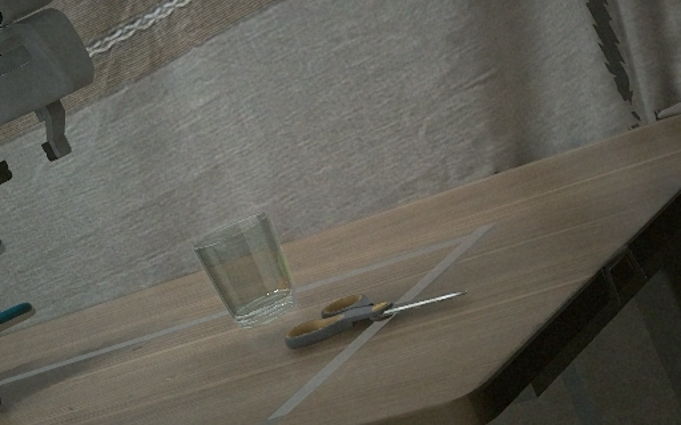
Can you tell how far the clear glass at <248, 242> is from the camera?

That's 1.90 meters.

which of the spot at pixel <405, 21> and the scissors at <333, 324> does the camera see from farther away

The spot at pixel <405, 21> is farther.

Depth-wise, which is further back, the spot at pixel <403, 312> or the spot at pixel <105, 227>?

The spot at pixel <105, 227> is further away.

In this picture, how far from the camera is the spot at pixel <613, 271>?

Its depth is about 1.58 meters.

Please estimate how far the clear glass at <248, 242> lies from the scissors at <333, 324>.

~0.20 meters

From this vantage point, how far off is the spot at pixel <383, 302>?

1.79 meters from the camera.

